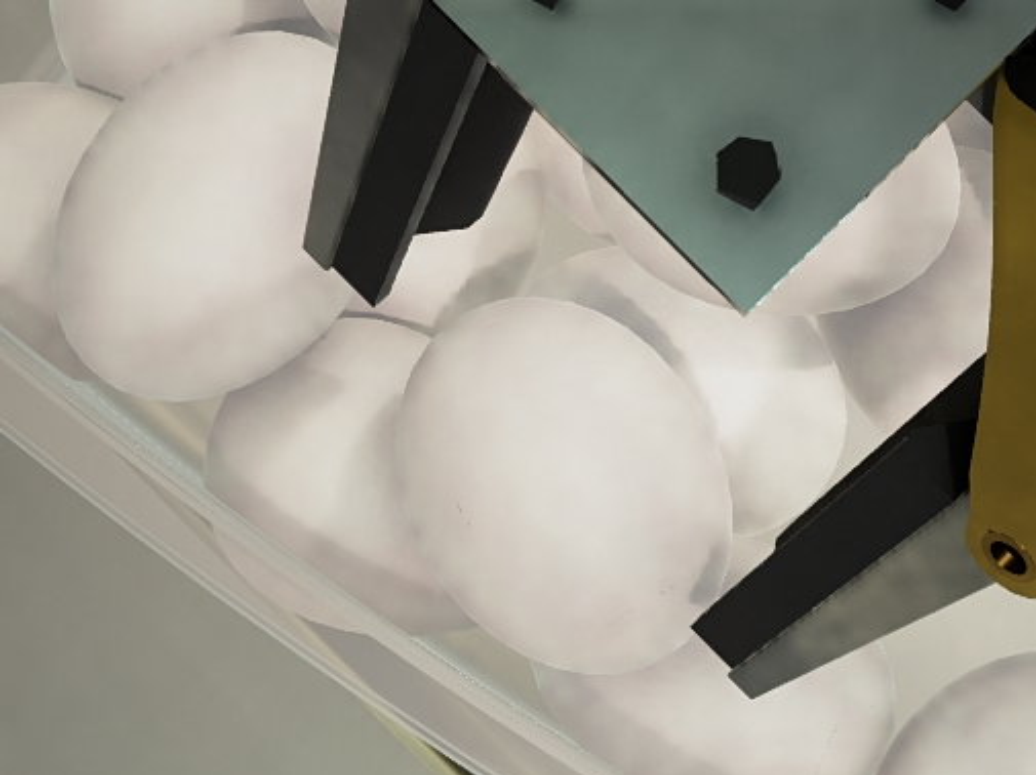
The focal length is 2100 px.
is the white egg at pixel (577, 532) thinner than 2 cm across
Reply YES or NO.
NO.
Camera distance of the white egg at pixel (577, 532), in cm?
26.5 cm.
